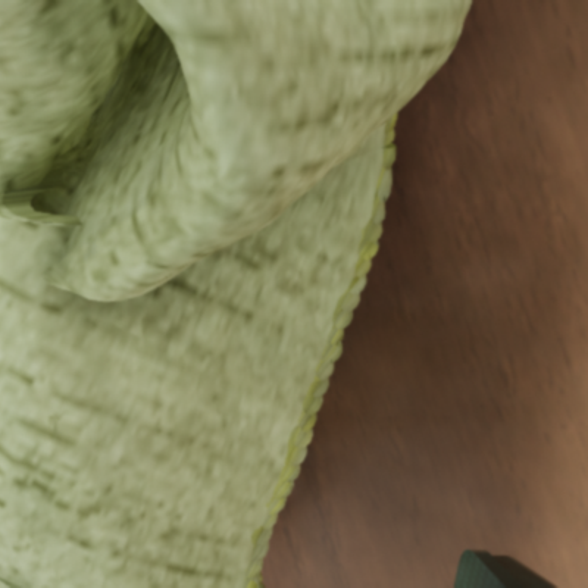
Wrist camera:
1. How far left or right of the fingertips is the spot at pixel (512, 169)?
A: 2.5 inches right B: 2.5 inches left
A
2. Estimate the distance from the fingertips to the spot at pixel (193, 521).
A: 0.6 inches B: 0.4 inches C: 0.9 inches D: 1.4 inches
D
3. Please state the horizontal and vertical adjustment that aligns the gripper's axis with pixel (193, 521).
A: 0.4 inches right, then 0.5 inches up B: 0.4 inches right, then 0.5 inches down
B
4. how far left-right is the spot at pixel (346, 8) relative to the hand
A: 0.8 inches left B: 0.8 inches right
B
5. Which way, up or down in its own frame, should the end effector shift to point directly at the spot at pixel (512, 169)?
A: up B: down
A
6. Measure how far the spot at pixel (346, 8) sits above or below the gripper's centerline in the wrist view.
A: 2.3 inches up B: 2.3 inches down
A
